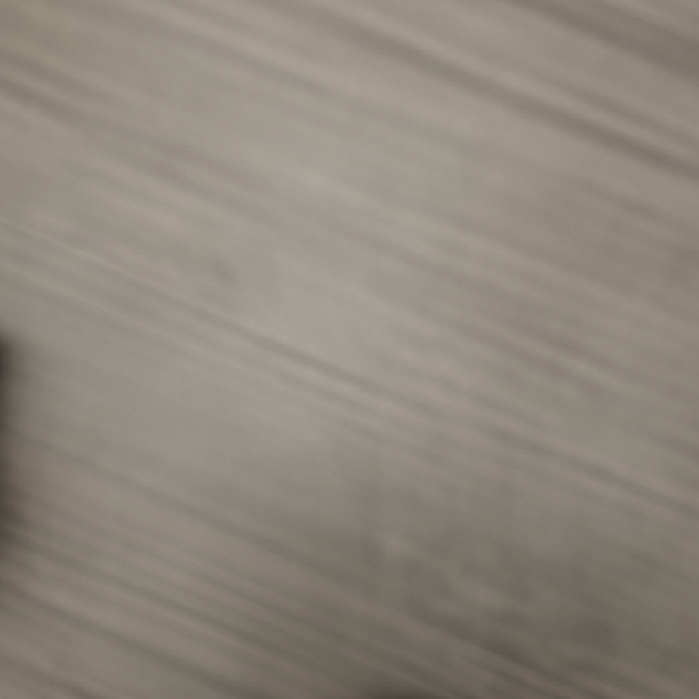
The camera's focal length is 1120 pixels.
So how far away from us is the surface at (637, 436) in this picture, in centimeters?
Approx. 22.6 cm.
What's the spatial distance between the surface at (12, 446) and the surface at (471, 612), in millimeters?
Approx. 99 mm.
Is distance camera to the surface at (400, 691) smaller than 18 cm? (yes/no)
No.
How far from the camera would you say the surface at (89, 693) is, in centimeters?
Approx. 22.6 cm.
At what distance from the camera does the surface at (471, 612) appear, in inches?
Approx. 8.9 in.
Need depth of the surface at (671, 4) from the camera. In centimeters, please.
Approx. 22.5 cm.
